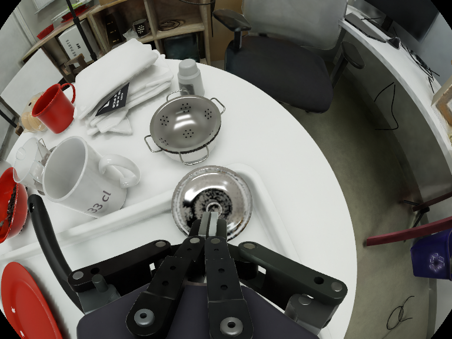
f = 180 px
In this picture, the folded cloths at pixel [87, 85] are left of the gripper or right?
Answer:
left
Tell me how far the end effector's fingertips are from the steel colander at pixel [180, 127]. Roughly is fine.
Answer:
18 centimeters
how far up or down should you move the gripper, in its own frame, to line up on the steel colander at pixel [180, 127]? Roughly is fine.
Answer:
up 8 centimeters
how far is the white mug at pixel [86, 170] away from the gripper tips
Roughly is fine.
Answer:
14 centimeters
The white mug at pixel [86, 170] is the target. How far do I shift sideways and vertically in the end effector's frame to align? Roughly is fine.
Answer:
left 13 centimeters and up 4 centimeters
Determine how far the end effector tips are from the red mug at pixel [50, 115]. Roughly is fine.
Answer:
39 centimeters
